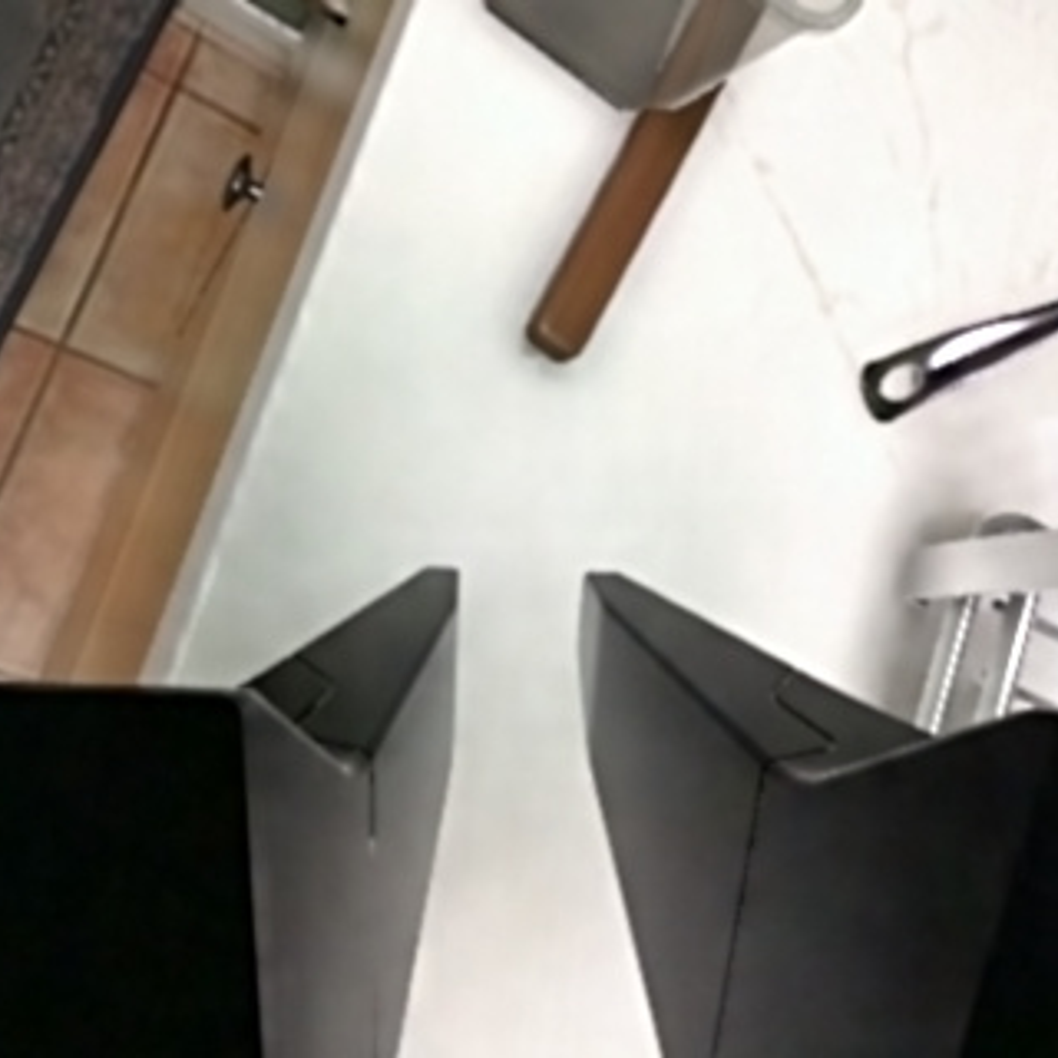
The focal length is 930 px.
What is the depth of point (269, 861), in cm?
3.7
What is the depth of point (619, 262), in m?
0.215
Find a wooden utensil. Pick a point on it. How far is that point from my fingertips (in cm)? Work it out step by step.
Where the fingertips would meet: pixel (519, 614), depth ≈ 10.8 cm
Wooden utensil: pixel (619, 190), depth ≈ 21.7 cm
Forward = object depth - fingertip depth = 21.7 - 10.8 = 10.9 cm
Right of the fingertips ≈ 2.8 cm
Down from the fingertips ≈ -8.9 cm
Total distance = √(forward² + right² + down²) = √(10.9² + 2.8² + (-8.9)²) = 14.3 cm
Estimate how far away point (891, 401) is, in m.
0.262
